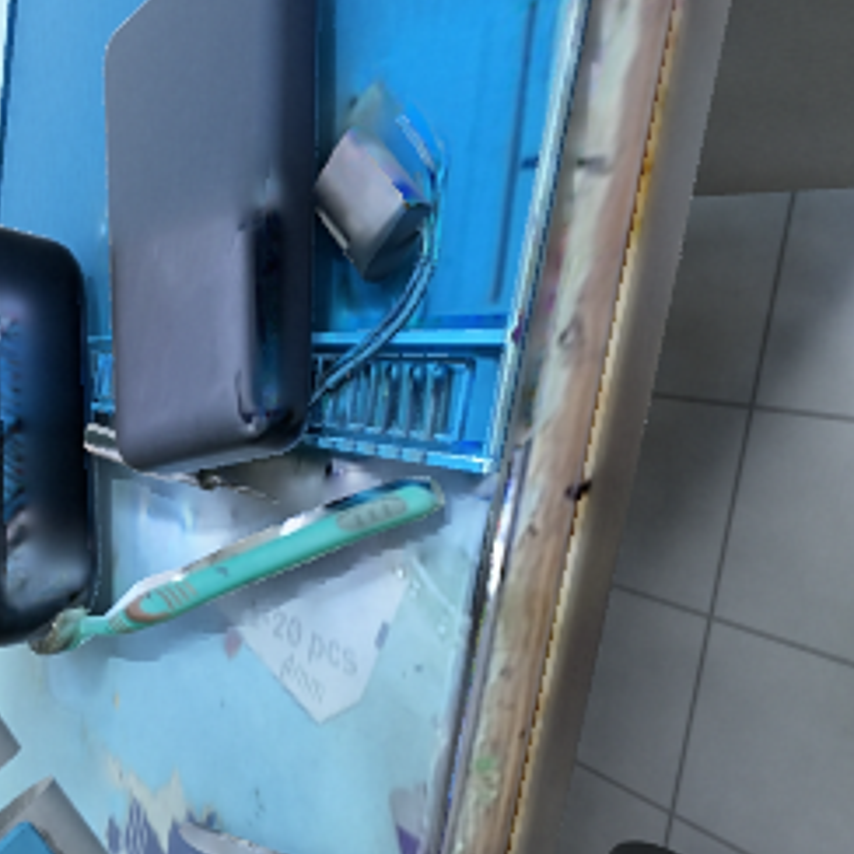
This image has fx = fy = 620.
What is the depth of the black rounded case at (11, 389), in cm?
20.8
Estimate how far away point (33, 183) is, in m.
0.277
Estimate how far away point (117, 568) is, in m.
0.225
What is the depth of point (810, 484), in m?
0.804
